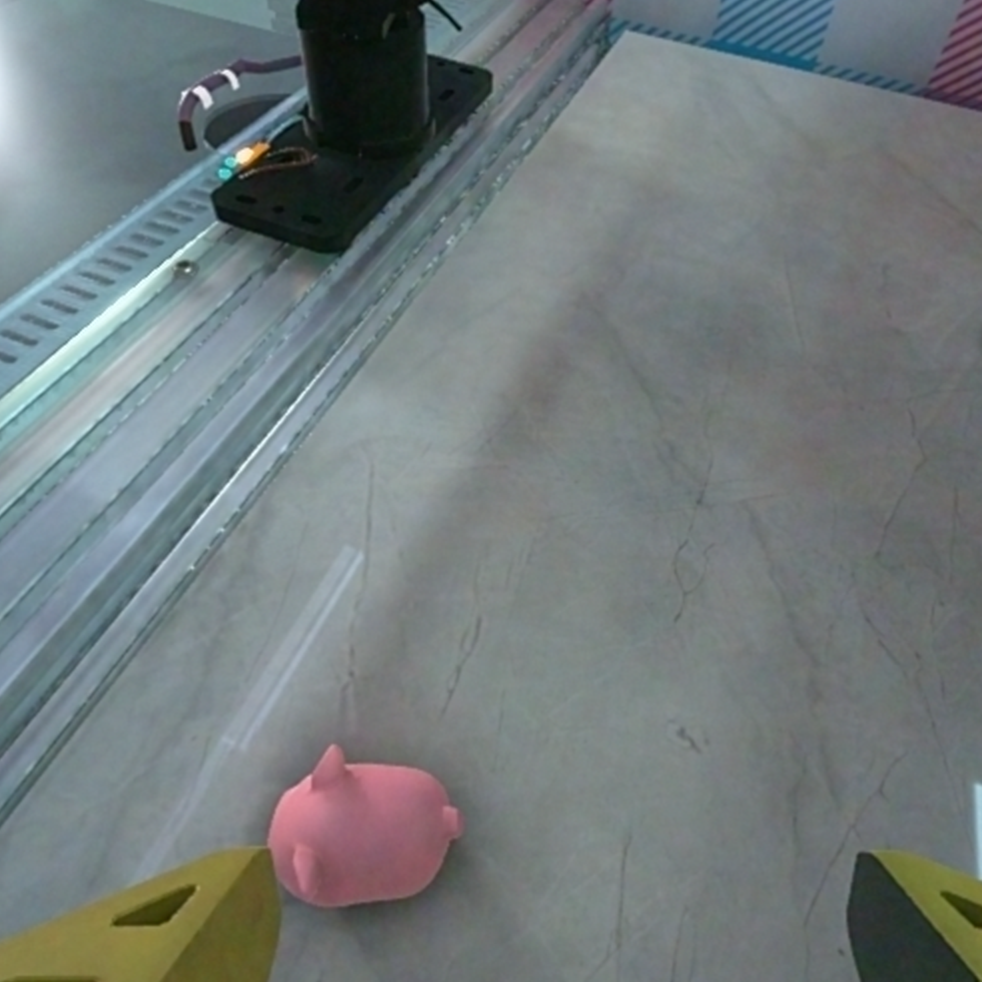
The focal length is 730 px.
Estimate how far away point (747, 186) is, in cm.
43.8
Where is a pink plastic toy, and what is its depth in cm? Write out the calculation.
Pixel: (396, 855)
Opposite edges: (275, 809), (442, 859)
Span in the image = √((442 - 275)² + (859 - 809)²) = 174 px
True span ≈ 4.4 cm
Depth = focal length · true span / span in the image = 730 · 4.4 / 174 = 18.5 cm
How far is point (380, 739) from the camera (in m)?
0.215
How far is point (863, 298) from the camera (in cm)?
37.5
